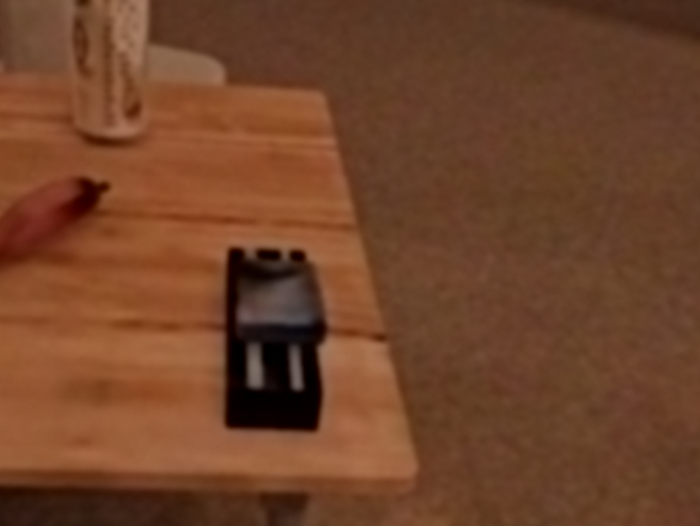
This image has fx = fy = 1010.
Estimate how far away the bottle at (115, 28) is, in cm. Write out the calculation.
Real span: about 6.3 cm
Edge pixels: (73, 28), (147, 28)
Apparent span = 147 - 73 = 74 px
Depth = focal length * real span / apparent span = 1010 * 6.3 / 74 = 86.0 cm
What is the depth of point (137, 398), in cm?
61.2
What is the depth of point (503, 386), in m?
1.426
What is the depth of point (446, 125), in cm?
223.6
